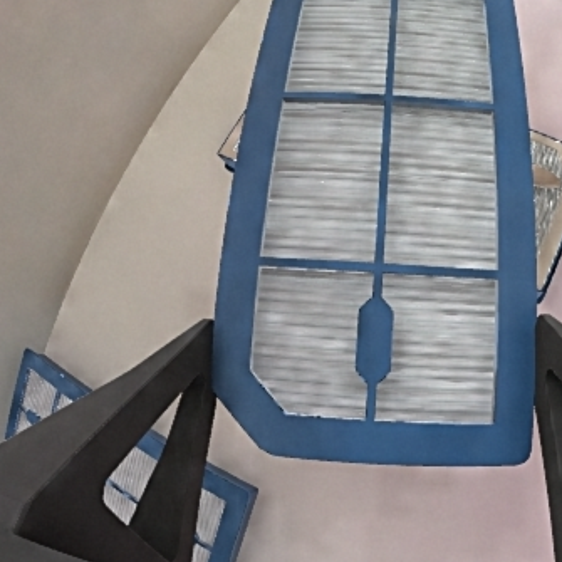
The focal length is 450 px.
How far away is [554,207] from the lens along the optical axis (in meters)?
0.188

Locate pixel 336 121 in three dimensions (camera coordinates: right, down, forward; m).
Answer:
(0.015, -0.048, 0.129)

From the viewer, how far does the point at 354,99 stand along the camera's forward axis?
126 millimetres

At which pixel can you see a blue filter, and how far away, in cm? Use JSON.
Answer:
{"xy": [349, 171], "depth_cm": 12.6}

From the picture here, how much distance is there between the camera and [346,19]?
0.137 meters

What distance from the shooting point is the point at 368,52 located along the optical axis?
13.2cm

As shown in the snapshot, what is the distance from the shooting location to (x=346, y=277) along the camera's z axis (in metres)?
0.120

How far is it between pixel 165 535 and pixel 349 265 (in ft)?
0.274

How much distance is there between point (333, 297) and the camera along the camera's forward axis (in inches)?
4.73

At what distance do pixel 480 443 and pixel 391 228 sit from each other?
0.062m

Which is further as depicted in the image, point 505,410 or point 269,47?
point 269,47

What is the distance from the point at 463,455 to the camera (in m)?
0.102

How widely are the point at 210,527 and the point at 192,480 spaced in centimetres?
14.4

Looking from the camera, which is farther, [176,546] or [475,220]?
[475,220]

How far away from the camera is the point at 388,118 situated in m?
0.122

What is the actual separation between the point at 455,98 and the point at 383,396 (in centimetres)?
9.2

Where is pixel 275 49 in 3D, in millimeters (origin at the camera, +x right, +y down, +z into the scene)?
(-5, -75, 135)

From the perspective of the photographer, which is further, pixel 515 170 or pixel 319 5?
pixel 319 5
